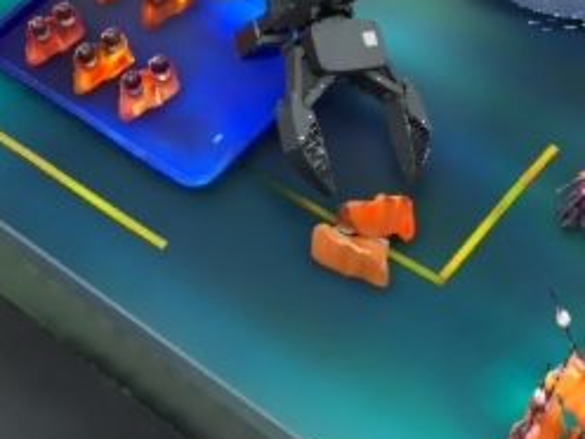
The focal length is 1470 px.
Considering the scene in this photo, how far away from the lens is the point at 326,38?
1.335 metres

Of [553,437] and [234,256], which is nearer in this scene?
[553,437]

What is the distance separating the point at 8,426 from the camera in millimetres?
1822

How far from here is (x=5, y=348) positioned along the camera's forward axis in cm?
189.3

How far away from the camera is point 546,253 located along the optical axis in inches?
53.70

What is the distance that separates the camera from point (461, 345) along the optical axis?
4.286 feet

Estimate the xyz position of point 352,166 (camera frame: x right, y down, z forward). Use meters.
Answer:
(0.058, -0.052, 1.437)

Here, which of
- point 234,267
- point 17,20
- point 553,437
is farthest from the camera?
point 17,20

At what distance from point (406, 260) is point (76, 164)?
34.4cm

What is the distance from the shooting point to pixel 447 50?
5.009ft

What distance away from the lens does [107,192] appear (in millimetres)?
1429

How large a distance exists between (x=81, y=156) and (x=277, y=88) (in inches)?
8.37

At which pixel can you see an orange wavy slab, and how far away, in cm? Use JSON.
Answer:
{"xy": [383, 215], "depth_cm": 135.1}

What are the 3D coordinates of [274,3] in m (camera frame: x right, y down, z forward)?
(-0.017, -0.208, 1.412)

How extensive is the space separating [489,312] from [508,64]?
1.003 ft

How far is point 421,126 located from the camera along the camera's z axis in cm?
138.4

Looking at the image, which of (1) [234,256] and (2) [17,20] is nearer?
(1) [234,256]

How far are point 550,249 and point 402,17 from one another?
33.0cm
